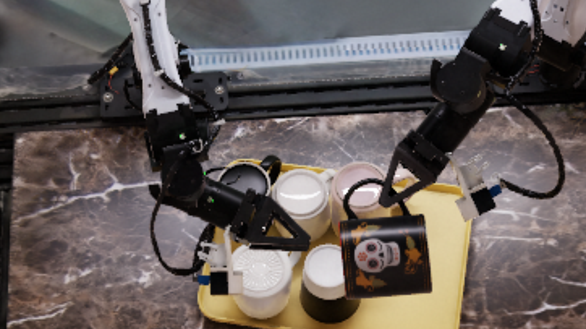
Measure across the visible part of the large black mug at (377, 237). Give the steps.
Actual span ≈ 11.2 cm
Edges: (340, 241), (427, 233)
Span in the image = √((427 − 340)² + (241 − 233)²) = 87 px
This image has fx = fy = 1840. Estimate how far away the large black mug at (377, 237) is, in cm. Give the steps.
Depth = focal length × actual span ÷ span in the image = 1840 × 11.2 ÷ 87 = 236.9 cm
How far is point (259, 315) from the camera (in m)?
2.67
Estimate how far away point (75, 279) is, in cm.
276.3
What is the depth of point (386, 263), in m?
2.38
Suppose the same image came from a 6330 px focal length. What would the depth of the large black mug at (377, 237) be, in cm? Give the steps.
Depth = focal length × actual span ÷ span in the image = 6330 × 11.2 ÷ 87 = 814.9 cm
